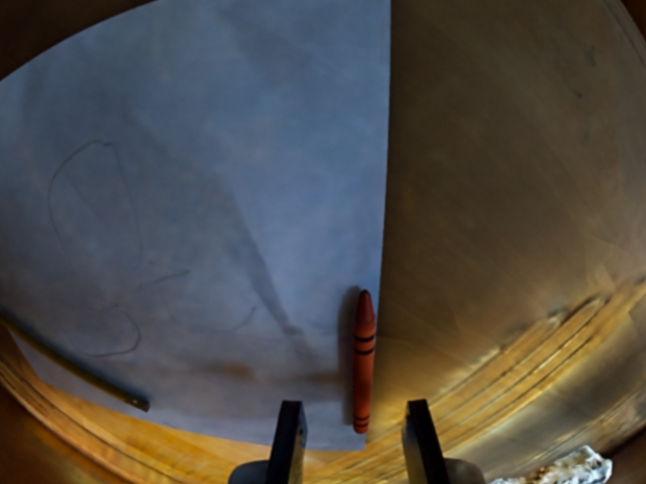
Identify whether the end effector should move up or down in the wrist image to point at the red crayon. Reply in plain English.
Move the hand up.
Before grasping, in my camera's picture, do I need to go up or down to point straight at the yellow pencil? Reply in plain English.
Go down.
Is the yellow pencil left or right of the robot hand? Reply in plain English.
Left.
